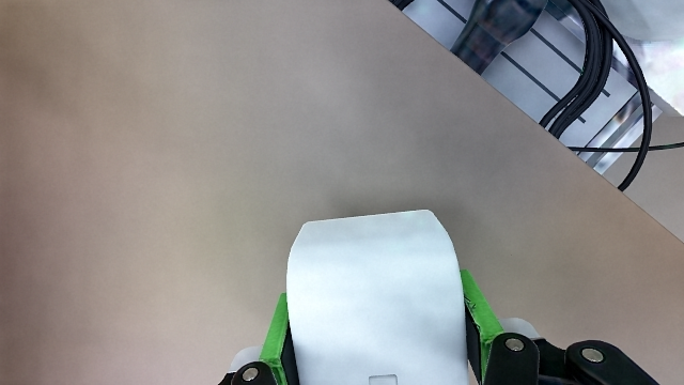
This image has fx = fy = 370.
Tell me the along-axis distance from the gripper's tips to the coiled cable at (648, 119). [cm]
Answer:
12.5
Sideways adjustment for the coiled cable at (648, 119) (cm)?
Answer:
19.3 to the right
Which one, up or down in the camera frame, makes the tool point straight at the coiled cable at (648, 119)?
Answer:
up
